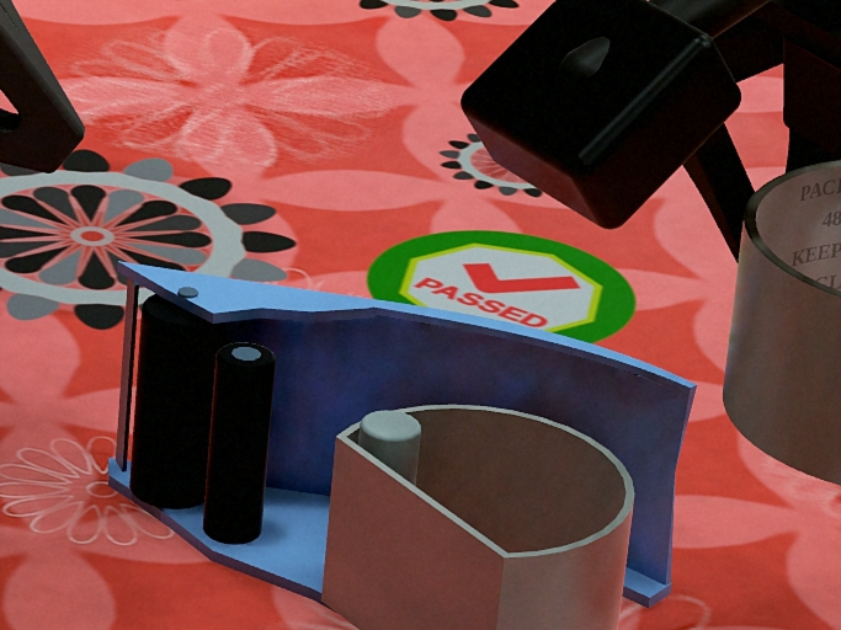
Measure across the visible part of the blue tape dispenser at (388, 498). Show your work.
Real size ≈ 14.3 cm
Edges: (109, 457), (672, 541)
Size in the image = √((672 − 109)² + (541 − 457)²) = 569 px
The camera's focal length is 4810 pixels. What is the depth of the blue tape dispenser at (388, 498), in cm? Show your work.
Depth = focal length × real size / size in the image = 4810 × 14.3 / 569 = 120.9 cm
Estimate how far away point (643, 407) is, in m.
1.162
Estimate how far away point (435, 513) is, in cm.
110.6
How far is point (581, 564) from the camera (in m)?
1.099
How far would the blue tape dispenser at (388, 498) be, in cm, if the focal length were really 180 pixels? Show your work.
Depth = focal length × real size / size in the image = 180 × 14.3 / 569 = 4.5 cm
